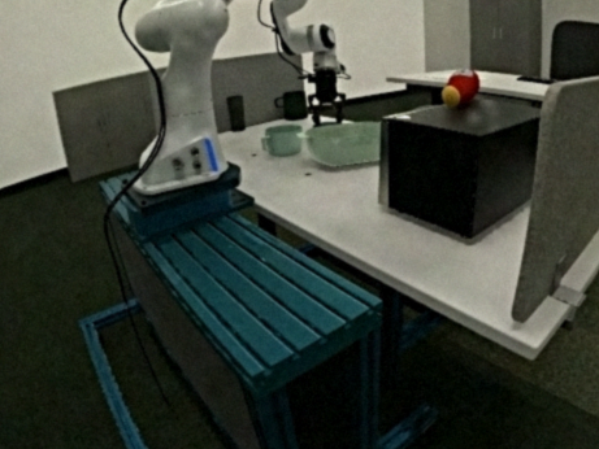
**Question:** how about the green cup at (281, 135), is it farther than 280 cm from the camera
(yes/no)
**Answer:** no

**Question:** Checking: how far is the large black box at (445, 156) from the black tumbler at (238, 120), in centimeters?
**Answer:** 119.1 cm

**Question:** Can you estimate how far the green cup at (281, 135) is from the green colander basket at (344, 145), in centimeters?
**Answer:** 25.4 cm

**Question:** Is the large black box at (445, 156) more distant from the camera than 97 cm? (yes/no)
**Answer:** no

**Question:** Give me the range from the camera to the black mug at (293, 101). (Unit: centimeters)
**Answer:** 179.1 cm

**Question:** Tell me if the red ketchup bottle at (456, 92) is beyond 50 cm from the camera. (yes/no)
**Answer:** yes

**Question:** Which one is deeper in the image, the green colander basket at (344, 145) or the black tumbler at (238, 120)?
**Answer:** the black tumbler

**Question:** camera-to-spot at pixel (112, 242) minus camera-to-spot at pixel (441, 231), in centimeters?
**Answer:** 142.7 cm

